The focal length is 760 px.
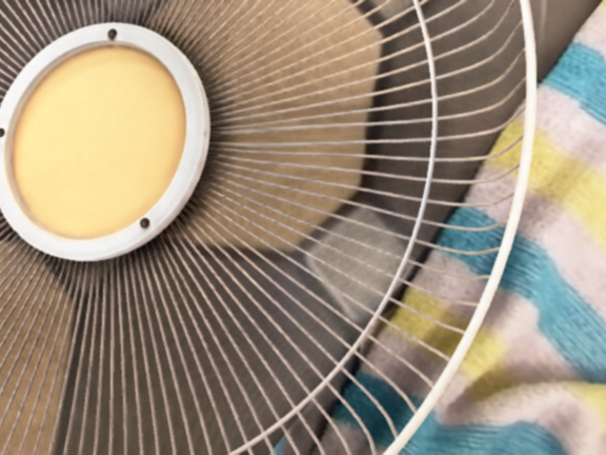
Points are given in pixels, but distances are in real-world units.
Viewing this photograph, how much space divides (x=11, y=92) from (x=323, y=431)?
9.82 inches

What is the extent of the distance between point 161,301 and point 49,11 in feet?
0.603

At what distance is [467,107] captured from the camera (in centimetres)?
36.1

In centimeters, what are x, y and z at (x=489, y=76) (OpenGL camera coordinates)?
(8.9, 7.2, -36.0)

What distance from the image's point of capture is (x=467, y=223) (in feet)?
1.137

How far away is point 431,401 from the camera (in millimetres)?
278

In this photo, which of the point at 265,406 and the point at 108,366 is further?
the point at 108,366

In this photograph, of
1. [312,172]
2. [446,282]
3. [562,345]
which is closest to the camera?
[562,345]

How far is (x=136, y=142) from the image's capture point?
0.399 m

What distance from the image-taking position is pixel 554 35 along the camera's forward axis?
0.354 meters

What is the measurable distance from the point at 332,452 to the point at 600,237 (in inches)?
6.00

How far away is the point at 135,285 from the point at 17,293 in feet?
0.241

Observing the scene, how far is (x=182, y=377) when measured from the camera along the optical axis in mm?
381

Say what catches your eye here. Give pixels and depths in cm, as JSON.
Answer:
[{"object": "white wire fan cage", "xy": [83, 131], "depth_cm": 41.1}]

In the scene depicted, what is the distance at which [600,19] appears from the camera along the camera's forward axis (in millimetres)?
344

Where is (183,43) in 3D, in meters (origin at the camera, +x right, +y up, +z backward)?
(-0.063, 0.098, -0.408)

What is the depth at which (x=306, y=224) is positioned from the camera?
37.5 centimetres

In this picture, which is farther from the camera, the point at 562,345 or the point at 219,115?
the point at 219,115
